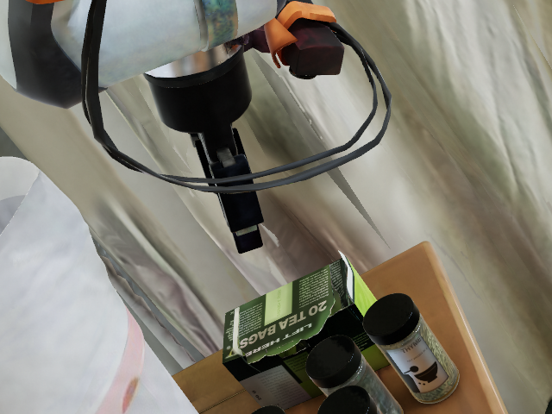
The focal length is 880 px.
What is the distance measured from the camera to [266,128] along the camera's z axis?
1.24 metres

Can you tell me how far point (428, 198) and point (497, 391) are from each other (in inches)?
27.80

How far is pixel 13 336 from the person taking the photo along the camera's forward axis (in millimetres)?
582

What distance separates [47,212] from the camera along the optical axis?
2.008 ft

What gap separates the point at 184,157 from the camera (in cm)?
125.6

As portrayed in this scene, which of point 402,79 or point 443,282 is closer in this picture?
point 443,282

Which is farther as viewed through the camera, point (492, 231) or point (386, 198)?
point (492, 231)

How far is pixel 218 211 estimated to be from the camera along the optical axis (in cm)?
129.9

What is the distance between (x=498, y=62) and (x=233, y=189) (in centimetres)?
87.9

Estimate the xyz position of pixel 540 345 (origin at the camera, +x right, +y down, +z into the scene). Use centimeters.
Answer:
(48.5, 25.4, 161.5)

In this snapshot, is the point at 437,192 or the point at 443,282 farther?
the point at 437,192

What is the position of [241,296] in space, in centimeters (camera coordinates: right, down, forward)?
(-5.6, 14.6, 144.5)

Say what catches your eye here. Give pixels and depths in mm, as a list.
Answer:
- herb jar (420, 374): 705 mm

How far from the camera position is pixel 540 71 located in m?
1.31

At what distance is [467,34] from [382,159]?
0.23 meters

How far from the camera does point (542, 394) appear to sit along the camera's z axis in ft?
5.38

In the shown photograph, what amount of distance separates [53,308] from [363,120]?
2.580 ft

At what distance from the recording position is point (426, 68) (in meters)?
1.26
